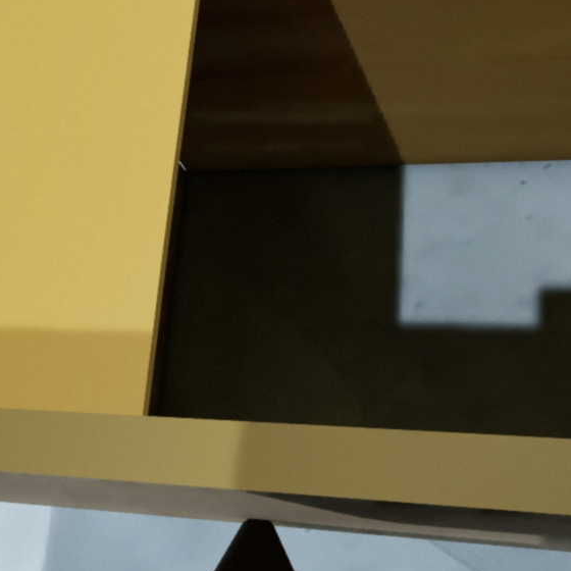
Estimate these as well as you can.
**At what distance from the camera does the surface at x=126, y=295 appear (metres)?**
0.197 metres

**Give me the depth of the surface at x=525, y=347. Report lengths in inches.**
18.8 inches

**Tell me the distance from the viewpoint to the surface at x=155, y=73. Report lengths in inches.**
8.6 inches

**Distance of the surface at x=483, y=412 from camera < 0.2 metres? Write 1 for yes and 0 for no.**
0

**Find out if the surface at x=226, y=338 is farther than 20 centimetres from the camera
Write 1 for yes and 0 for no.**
1

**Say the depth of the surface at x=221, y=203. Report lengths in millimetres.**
564 millimetres

